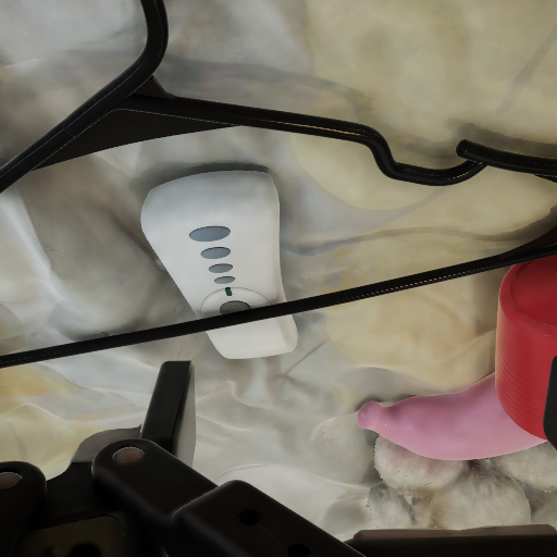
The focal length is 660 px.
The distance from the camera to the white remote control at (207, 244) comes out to 29.0 centimetres.
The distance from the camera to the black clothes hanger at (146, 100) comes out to 22.2 centimetres.
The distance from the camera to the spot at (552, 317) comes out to 30.7 centimetres.
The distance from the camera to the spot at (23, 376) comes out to 41.8 centimetres.
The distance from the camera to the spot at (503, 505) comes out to 48.7 centimetres.
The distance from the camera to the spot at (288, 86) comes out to 25.2 centimetres.
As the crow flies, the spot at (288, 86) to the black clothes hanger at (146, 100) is 5.8 centimetres.
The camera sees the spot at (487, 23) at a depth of 22.5 centimetres.
